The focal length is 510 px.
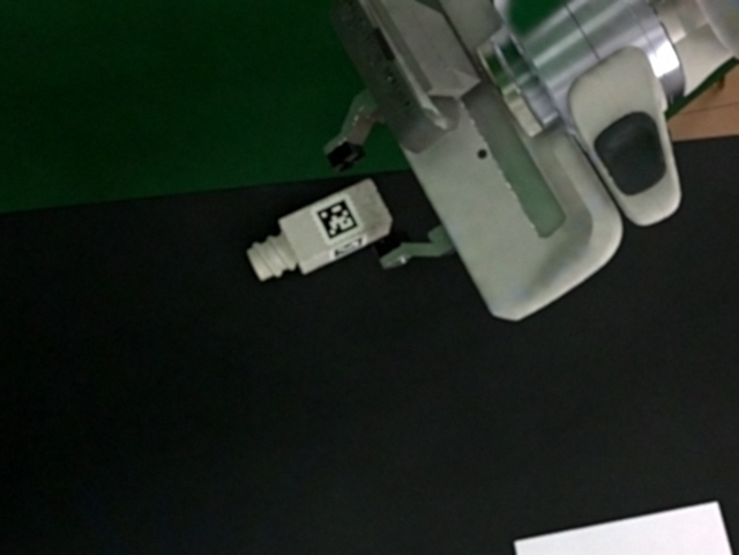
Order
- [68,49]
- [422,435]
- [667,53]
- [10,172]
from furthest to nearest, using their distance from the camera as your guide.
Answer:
1. [10,172]
2. [68,49]
3. [422,435]
4. [667,53]

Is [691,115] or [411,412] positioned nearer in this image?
[411,412]

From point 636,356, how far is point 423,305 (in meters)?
0.144

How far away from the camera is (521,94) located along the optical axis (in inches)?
9.10

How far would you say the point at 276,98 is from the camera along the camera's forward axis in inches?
28.02

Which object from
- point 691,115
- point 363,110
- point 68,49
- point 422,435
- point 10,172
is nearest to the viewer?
point 363,110

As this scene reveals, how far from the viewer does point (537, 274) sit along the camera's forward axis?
24.4cm

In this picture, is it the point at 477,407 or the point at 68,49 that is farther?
the point at 68,49

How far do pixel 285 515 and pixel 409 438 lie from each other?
87mm

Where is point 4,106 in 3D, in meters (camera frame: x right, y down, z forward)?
(-0.411, -0.191, 0.570)

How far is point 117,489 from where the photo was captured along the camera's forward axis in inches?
11.91

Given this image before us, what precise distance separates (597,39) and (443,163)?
0.087 meters

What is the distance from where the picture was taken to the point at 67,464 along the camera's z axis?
0.304 m

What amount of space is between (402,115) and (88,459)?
27.0 cm

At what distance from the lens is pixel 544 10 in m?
0.210

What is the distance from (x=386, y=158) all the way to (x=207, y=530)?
79.4 centimetres

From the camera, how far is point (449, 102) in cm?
22.0

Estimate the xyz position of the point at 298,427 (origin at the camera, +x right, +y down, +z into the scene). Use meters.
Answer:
(-0.044, 0.092, 0.314)

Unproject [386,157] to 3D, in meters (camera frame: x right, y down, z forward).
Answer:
(0.032, -0.231, 0.980)

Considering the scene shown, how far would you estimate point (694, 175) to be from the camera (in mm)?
359

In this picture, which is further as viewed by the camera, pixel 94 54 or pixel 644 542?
pixel 94 54

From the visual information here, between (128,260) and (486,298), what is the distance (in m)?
0.228

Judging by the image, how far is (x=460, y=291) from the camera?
1.099 ft
